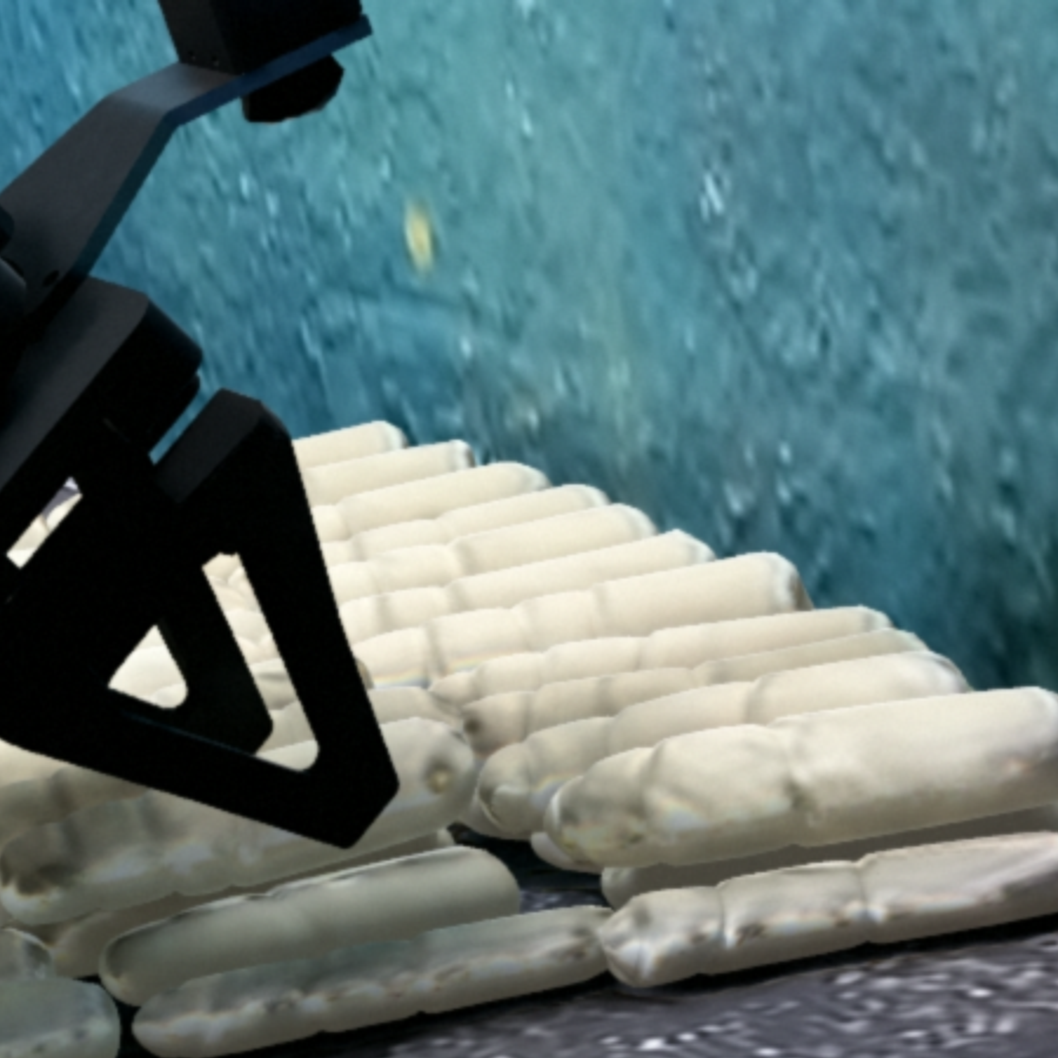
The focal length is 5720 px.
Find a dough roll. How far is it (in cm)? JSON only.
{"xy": [995, 755], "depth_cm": 96.2}
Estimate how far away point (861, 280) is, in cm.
105.3
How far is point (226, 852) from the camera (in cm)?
96.8
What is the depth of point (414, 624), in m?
1.08
